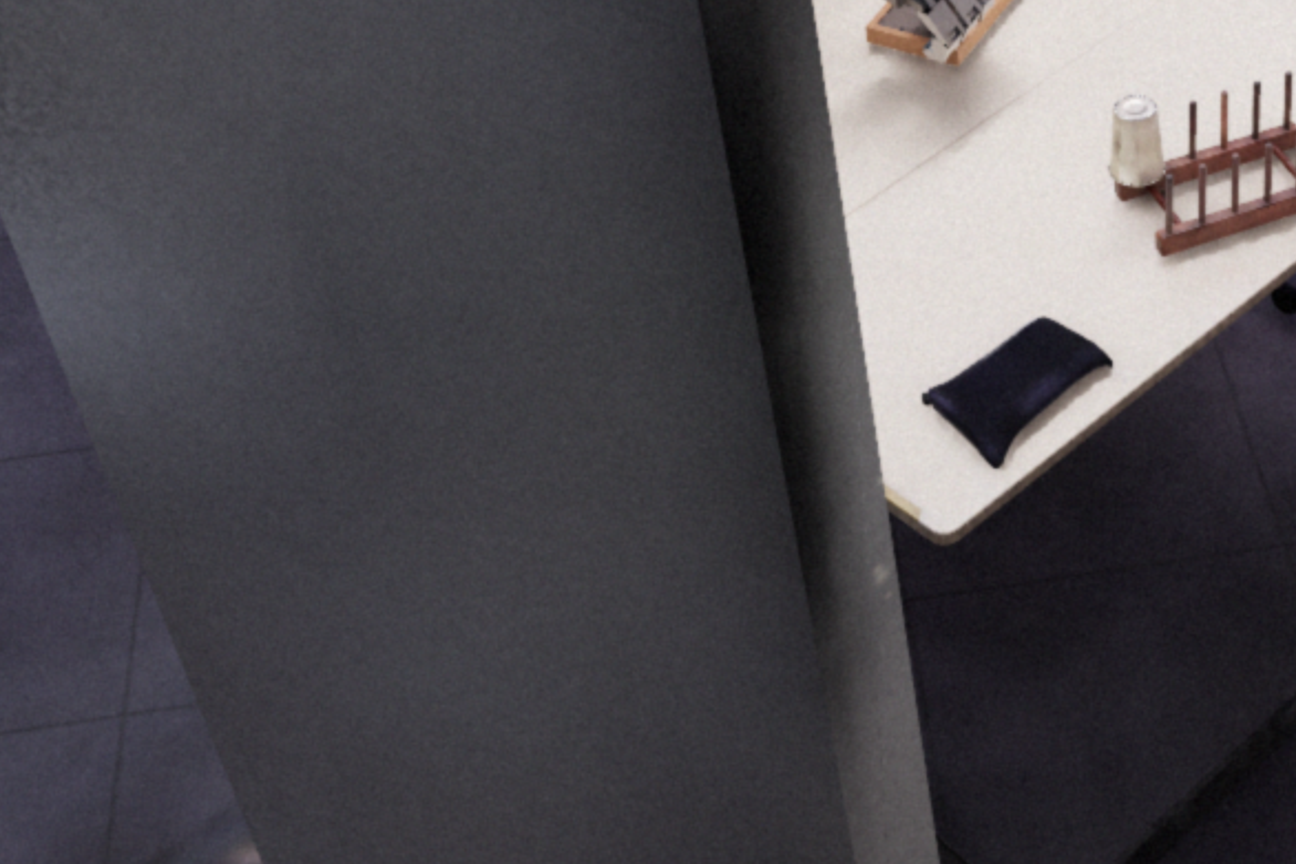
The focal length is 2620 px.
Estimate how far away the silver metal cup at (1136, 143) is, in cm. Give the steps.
Real size: about 9.9 cm
Edge pixels: (1136, 95), (1136, 187)
Apparent size = 187 - 95 = 92 px
Depth = focal length * real size / apparent size = 2620 * 9.9 / 92 = 281.9 cm
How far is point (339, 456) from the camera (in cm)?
224.2
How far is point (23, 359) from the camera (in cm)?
388.1
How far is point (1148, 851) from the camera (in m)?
3.03
